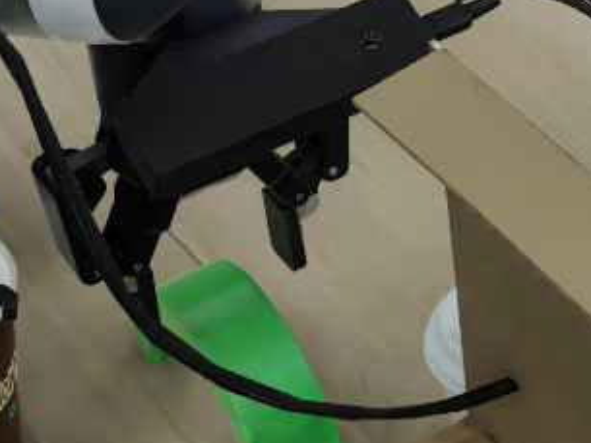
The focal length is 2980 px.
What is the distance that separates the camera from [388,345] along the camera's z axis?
1424mm

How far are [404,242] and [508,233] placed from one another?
42.7 centimetres

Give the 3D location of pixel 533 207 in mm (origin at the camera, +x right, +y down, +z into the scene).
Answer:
(84, -5, 1058)

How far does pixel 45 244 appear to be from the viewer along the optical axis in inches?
59.25

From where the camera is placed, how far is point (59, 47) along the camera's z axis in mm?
1624

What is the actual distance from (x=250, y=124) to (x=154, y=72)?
0.048 meters

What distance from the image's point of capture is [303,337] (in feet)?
4.707

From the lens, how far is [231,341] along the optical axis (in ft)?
4.394

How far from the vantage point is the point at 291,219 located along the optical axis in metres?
1.326

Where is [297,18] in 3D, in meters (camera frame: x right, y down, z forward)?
(0.001, -0.082, 1.195)

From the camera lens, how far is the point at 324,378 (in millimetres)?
1413

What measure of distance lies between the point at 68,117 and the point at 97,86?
0.336 meters

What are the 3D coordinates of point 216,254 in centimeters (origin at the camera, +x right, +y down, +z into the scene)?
(-4.0, 1.6, 148.6)

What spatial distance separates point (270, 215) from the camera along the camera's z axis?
134.3 centimetres

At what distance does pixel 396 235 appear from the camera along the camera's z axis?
4.861ft

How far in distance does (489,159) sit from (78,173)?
239 millimetres
